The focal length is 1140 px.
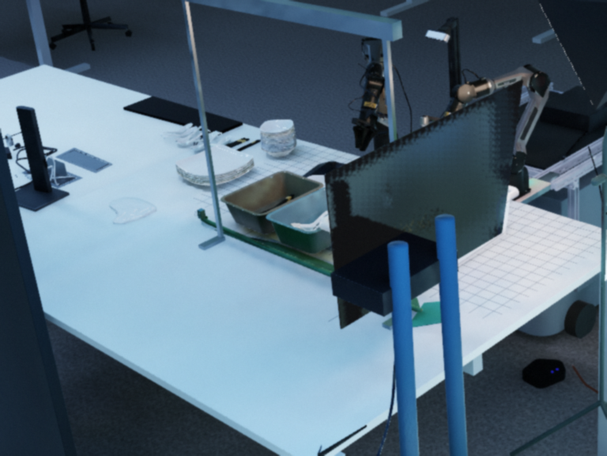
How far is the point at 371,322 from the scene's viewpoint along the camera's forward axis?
319.0 cm

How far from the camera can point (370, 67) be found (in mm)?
3960

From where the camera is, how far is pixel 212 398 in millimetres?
2935

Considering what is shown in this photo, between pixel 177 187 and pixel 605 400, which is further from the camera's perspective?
pixel 177 187

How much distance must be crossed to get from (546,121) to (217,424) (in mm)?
1735

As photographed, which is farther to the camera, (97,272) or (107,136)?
(107,136)

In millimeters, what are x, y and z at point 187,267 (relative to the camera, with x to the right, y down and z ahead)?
(-367, 124, 3610)

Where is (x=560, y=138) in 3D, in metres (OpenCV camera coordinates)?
(0.979, -0.341, 4.335)

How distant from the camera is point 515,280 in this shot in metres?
3.32

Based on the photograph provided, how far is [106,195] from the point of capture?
418.9cm

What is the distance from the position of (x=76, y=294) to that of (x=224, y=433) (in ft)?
2.83

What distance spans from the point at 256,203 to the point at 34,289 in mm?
902

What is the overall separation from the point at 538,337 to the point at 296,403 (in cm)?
178.8

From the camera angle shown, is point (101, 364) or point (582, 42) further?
point (101, 364)

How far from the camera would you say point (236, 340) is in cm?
317.8

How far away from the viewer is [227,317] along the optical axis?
330.2 cm

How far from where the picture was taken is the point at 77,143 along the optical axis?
4711 millimetres

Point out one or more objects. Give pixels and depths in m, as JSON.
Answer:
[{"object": "clear sheet", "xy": [137, 205], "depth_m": 4.060}, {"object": "flat black slab", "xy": [153, 106], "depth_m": 4.987}, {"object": "brown bin", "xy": [251, 206], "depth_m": 3.911}, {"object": "monitor stand", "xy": [27, 118], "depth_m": 4.123}, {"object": "dish", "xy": [273, 126], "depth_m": 4.381}]
